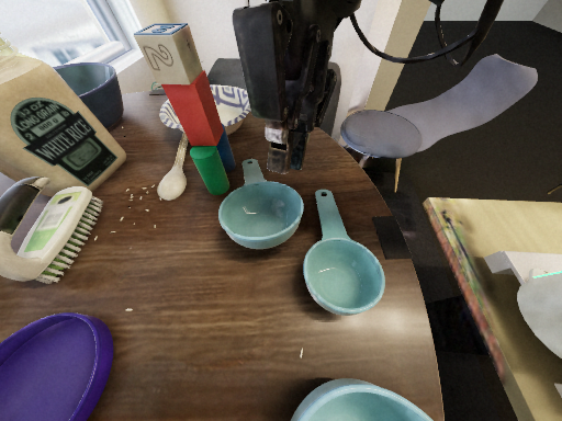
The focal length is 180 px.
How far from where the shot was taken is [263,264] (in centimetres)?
18.7

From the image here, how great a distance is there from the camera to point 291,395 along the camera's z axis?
0.133 m

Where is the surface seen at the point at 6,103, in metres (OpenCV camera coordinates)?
(-0.247, -0.096, 0.166)

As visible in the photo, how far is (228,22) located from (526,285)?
6.252 feet

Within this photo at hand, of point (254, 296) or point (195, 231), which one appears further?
point (195, 231)

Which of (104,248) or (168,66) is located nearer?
(168,66)

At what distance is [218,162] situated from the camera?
0.683 feet

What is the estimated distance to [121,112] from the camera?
1.117 ft

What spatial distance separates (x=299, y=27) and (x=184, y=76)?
0.092 metres

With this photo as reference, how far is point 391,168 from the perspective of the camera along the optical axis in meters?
1.772

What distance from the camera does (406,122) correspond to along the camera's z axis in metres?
1.330

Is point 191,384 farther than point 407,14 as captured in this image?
No

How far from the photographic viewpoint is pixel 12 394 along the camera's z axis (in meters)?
0.135

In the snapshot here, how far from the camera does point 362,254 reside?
0.163 m

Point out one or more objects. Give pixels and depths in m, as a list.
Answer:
- large teal measuring cup (276, 222): 0.209 m
- white toy block (176, 61): 0.139 m
- small teal measuring cup (343, 291): 0.165 m
- red toy block (193, 105): 0.167 m
- green cylinder (205, 160): 0.194 m
- beige spoon (175, 182): 0.239 m

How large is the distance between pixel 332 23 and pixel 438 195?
1.929 metres

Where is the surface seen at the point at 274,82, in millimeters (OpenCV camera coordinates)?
(-4, -81, 116)

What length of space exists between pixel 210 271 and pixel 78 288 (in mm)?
126
